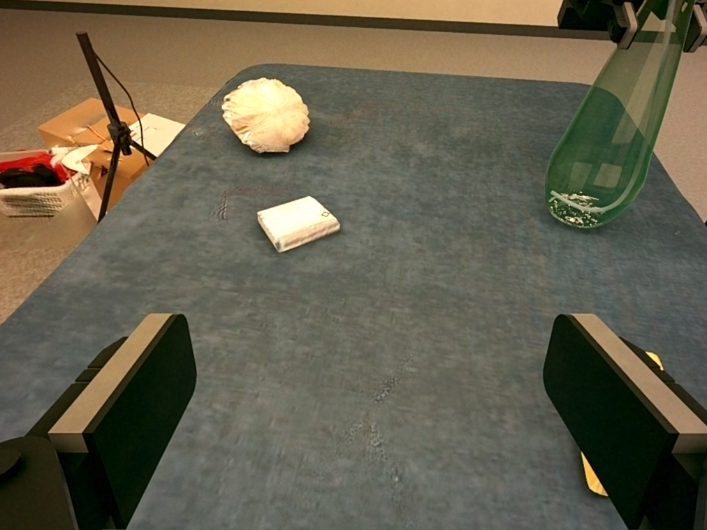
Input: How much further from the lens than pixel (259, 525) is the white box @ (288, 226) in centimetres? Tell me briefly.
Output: 18.5 cm.
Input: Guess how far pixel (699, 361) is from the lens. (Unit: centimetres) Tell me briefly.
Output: Pixel (699, 361) sits about 36.1 cm away.
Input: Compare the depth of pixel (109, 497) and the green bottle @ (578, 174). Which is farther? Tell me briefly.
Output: The green bottle @ (578, 174) is deeper.
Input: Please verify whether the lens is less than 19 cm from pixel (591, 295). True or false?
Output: false
